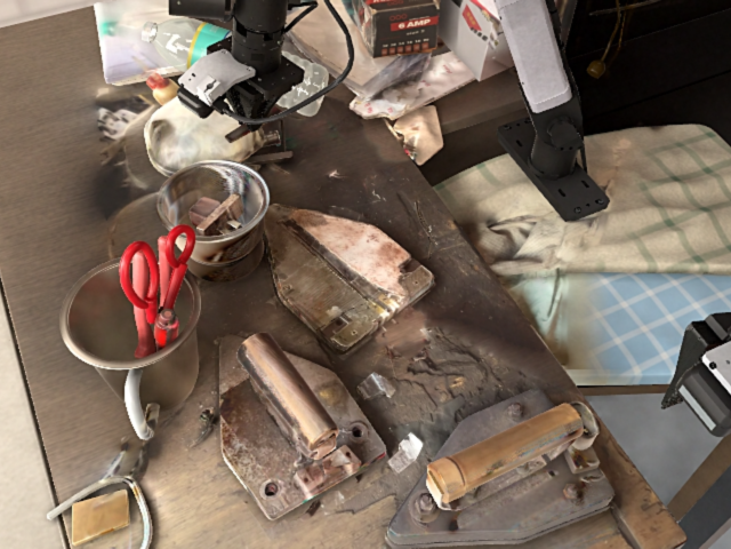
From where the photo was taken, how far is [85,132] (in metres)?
1.197

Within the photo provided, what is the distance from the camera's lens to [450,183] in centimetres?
121.8

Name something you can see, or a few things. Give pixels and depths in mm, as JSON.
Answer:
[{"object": "angular metal plate", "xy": [338, 268], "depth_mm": 1026}, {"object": "rusty metal fixture", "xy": [315, 416], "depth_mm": 808}]

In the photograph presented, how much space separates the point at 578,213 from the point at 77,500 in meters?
0.722

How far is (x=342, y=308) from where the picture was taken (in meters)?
0.988

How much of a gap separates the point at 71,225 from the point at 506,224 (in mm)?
613

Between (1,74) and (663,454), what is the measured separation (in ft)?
4.971

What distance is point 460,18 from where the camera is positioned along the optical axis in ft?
4.079

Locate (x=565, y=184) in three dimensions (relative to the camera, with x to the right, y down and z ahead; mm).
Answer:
(284, -127, 1119)

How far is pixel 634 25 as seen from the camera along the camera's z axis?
4.547ft

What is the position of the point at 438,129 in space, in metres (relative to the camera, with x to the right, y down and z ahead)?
(0.111, -0.221, 1.208)

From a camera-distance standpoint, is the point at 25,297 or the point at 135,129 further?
the point at 135,129

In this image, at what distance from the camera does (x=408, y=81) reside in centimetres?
124.6

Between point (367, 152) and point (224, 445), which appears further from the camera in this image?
point (367, 152)

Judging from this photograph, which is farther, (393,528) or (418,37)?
(418,37)

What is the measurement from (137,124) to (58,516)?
60.7cm

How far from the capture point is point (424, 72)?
1257 millimetres

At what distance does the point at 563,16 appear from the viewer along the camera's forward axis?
1224 mm
